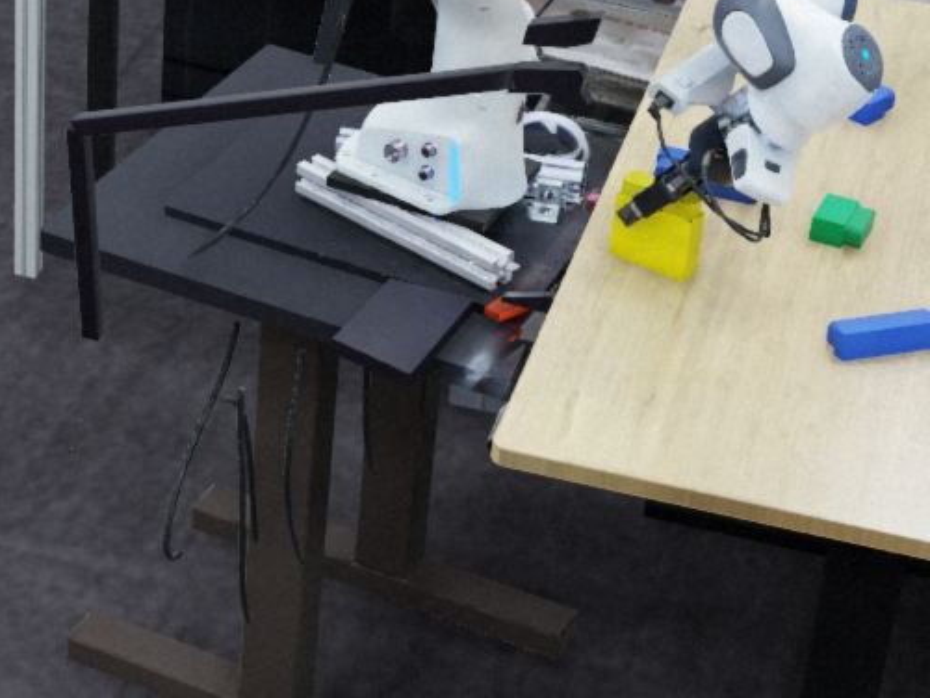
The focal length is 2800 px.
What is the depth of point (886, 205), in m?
3.248
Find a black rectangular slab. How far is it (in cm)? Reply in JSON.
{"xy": [416, 318], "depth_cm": 309.0}
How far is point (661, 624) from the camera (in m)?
3.808
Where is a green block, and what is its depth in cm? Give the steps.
Position in the image: (834, 219)
Edges: (813, 214), (870, 230)
Span in the image = √((870 − 813)² + (230 − 214)²) = 59 px
True span ≈ 6.7 cm
Distance from the camera = focal length × true span / span in the image = 2800 × 6.7 / 59 = 318.0 cm
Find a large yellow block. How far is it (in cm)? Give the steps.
Position in the image: (646, 249)
Edges: (610, 244), (697, 264)
Span in the image = √((697 − 610)² + (264 − 244)²) = 89 px
True span ≈ 10.0 cm
Distance from the camera = focal length × true span / span in the image = 2800 × 10.0 / 89 = 314.6 cm
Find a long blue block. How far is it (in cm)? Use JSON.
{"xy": [899, 333], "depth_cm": 295.6}
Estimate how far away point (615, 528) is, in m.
3.991
